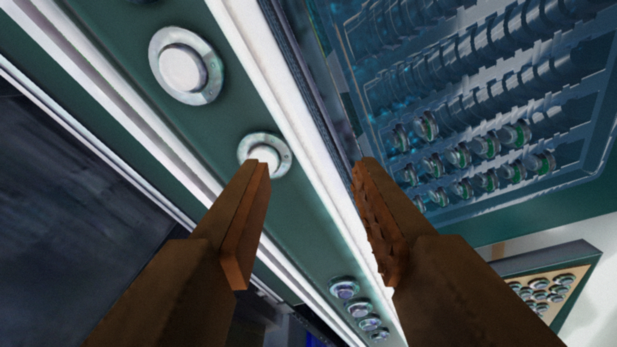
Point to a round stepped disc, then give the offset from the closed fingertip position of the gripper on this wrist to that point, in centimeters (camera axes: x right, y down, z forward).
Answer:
(398, 132), offset (8.3, -3.9, 11.0)

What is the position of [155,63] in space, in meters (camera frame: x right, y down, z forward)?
(-0.070, -0.051, 0.088)

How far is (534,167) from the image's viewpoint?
20.3cm

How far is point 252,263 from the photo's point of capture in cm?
4.3

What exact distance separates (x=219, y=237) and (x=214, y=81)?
3.30 inches

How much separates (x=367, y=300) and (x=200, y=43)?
0.870ft

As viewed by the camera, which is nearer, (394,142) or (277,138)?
(277,138)

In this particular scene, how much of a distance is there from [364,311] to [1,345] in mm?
297

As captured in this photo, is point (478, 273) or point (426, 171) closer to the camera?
point (478, 273)

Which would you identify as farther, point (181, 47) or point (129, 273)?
point (129, 273)

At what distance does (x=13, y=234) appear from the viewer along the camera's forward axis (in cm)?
16.3

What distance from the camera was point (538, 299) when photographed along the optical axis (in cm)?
39.5

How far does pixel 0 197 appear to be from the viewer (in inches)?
6.53

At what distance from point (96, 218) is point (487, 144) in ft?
1.40

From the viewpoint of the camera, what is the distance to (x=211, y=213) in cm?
4.1

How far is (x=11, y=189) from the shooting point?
0.17 meters

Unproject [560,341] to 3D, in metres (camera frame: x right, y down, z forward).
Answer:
(0.026, 0.017, 0.019)

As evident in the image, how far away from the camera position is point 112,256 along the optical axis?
21.4 cm
